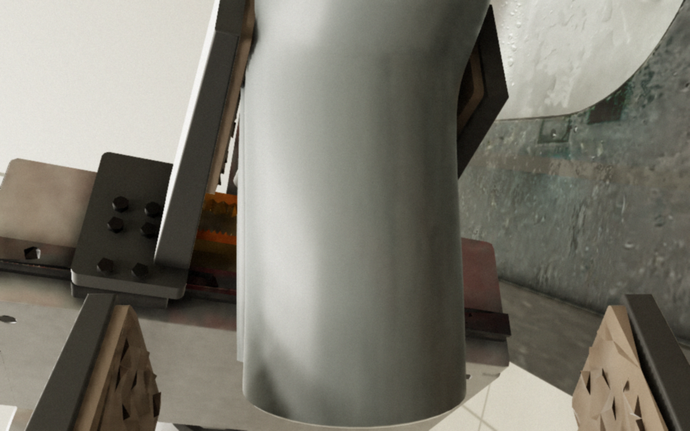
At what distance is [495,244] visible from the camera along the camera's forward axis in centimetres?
45.5

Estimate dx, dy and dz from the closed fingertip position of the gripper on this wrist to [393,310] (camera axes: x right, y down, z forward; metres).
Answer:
(0.003, -0.008, -0.007)

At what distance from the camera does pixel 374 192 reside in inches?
3.85

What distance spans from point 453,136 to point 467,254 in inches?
4.32

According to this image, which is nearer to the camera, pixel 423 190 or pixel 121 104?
pixel 423 190

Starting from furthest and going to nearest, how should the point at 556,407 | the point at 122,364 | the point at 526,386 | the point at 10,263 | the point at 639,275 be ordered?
the point at 526,386, the point at 556,407, the point at 639,275, the point at 10,263, the point at 122,364

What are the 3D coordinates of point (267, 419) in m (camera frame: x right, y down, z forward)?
(-0.027, 0.071, 0.237)

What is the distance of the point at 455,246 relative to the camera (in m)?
0.106

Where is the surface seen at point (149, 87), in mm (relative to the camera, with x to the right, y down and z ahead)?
(-505, -329, 1741)

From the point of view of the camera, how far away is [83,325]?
0.296ft

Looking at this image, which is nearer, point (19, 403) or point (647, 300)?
point (647, 300)

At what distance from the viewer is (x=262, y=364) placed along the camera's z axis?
101 mm

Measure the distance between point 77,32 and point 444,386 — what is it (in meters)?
1.787

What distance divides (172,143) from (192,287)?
5.442ft

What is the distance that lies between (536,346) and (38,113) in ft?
5.268

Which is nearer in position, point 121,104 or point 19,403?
point 19,403

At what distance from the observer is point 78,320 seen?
0.091 meters

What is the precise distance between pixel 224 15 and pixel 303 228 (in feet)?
0.127

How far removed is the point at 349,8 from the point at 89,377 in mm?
63

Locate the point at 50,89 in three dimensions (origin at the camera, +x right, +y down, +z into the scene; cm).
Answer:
(-73.1, -31.2, 167.4)

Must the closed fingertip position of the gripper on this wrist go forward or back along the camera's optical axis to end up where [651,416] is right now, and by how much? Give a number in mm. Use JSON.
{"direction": "back", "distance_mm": 21}

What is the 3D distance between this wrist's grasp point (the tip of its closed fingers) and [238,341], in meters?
0.023

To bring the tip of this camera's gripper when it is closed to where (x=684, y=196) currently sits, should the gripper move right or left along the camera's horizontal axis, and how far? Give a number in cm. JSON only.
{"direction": "right", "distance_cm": 15.2}

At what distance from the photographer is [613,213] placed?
35.1cm

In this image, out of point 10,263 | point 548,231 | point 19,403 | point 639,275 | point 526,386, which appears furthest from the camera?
point 526,386

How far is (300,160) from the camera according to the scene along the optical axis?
0.100 metres

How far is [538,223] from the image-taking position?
0.413 meters
